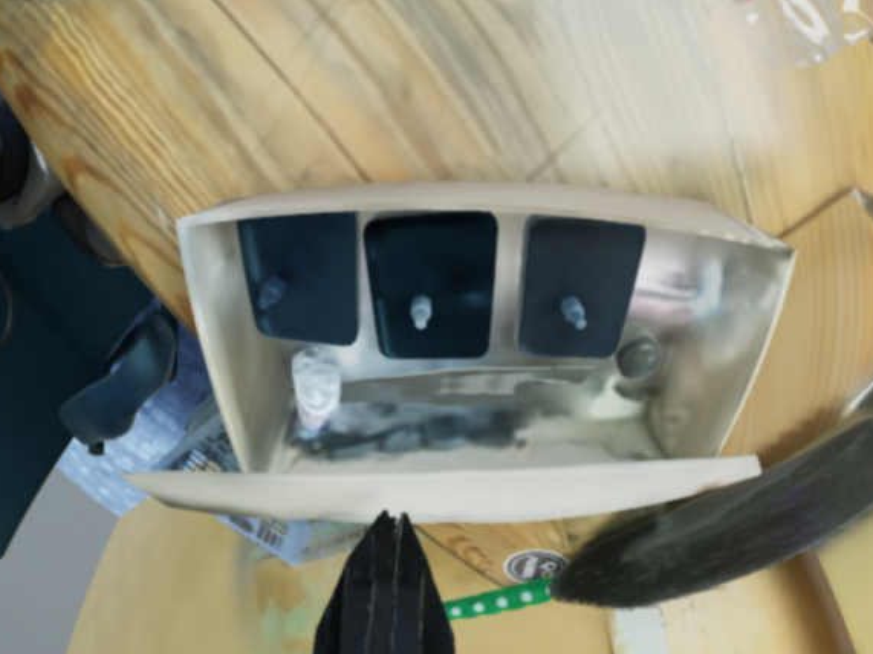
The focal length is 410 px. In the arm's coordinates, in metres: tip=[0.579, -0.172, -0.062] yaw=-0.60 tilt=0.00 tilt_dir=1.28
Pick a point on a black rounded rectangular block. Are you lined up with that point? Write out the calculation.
Black rounded rectangular block: pixel (424, 298)
Where the gripper would land: (396, 484)
Gap right in the picture ≈ 0.009 m
Gap up in the picture ≈ 0.042 m
Picture right, in the arm's axes = (cos(yaw), sin(yaw)) = (cos(-0.60), sin(-0.60)) = (0.825, -0.565)
Picture up, in the arm's axes = (-sin(yaw), cos(yaw)) = (0.565, 0.825)
Move = gap right × picture right + gap up × picture up = 0.009 × (0.825, -0.565) + 0.042 × (0.565, 0.825) = (0.031, 0.030) m
Goal = tip + move = (0.579, -0.172) + (0.031, 0.030) = (0.610, -0.142) m
Length of the move = √(0.031² + 0.030²) = 0.043 m
Lined up (within 0.02 m)? 0.043 ≥ 0.02, so no
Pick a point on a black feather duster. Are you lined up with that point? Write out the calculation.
Black feather duster: pixel (847, 469)
Where the gripper would land: (396, 484)
Gap right in the picture ≈ 0.295 m
Gap up in the picture ≈ -0.048 m, ignoring height (the point only appears above the landing spot because of the viewpoint)
Picture right, in the arm's axes = (cos(yaw), sin(yaw)) = (cos(-0.60), sin(-0.60)) = (0.825, -0.565)
Picture up, in the arm's axes = (-sin(yaw), cos(yaw)) = (0.565, 0.825)
Move = gap right × picture right + gap up × picture up = 0.295 × (0.825, -0.565) + (-0.048) × (0.565, 0.825) = (0.216, -0.206) m
Goal = tip + move = (0.579, -0.172) + (0.216, -0.206) = (0.795, -0.378) m
Length of the move = √(0.216² + (-0.206)²) = 0.298 m
Lined up (within 0.02 m)? 0.298 ≥ 0.02, so no
